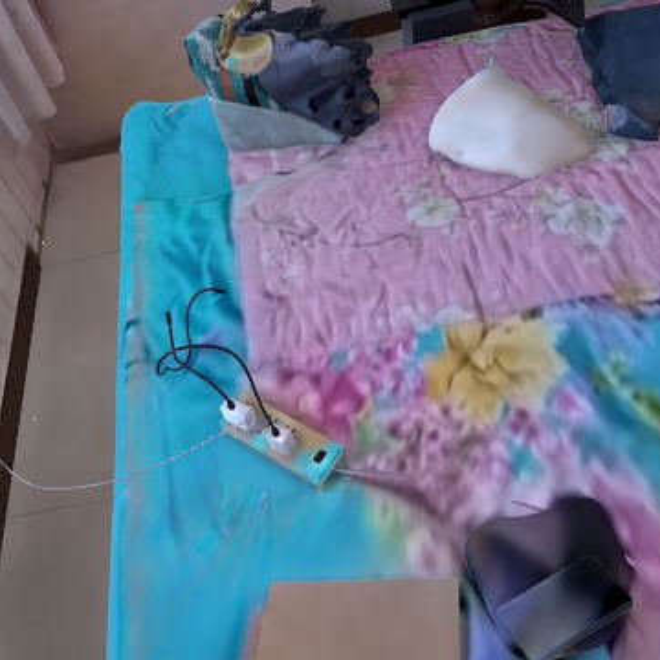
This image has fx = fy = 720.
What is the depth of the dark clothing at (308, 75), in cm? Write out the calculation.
Physical size ≈ 18.6 cm
Edge pixels: (292, 111), (334, 22)
Size in pixels = √((334 − 292)² + (111 − 22)²) = 98 px
Depth = focal length × physical size ÷ size in pixels = 720 × 18.6 ÷ 98 = 136.7 cm
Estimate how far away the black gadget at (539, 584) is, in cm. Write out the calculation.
Physical size ≈ 17.4 cm
Edge pixels: (485, 603), (625, 557)
Size in pixels = √((625 − 485)² + (603 − 557)²) = 147 px
Depth = focal length × physical size ÷ size in pixels = 720 × 17.4 ÷ 147 = 85.2 cm
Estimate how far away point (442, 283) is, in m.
1.168
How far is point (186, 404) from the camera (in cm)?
111.9
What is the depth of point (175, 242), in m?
1.337
